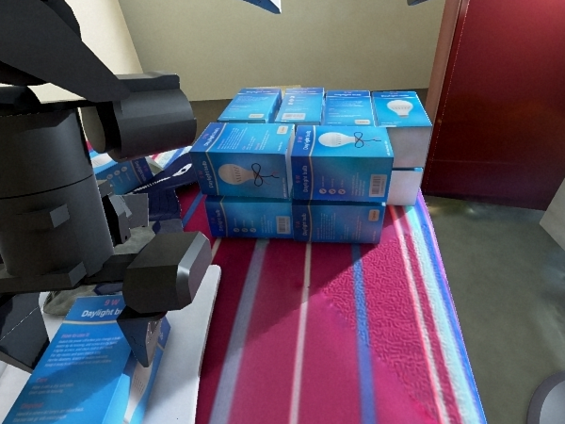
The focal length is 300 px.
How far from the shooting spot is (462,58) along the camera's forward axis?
1023 mm

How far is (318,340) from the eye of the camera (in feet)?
1.07

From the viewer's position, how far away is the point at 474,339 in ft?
3.45

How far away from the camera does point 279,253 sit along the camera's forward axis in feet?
1.33

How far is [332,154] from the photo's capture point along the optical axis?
0.32 m

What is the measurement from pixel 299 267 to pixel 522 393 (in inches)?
39.31

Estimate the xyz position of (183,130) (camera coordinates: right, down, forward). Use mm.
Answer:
(-78, -72, 248)

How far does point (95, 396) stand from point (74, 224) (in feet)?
0.40

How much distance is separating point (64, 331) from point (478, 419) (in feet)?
1.13

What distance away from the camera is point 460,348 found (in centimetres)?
30.4

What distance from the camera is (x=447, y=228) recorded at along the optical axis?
1.38 meters

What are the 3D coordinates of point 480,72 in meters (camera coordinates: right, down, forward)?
(0.811, -0.574, 1.034)

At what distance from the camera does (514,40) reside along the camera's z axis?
3.027ft

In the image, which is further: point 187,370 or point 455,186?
point 455,186

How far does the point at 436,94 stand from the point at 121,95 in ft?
4.93

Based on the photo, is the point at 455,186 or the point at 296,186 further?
the point at 455,186

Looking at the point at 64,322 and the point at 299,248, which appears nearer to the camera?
the point at 64,322
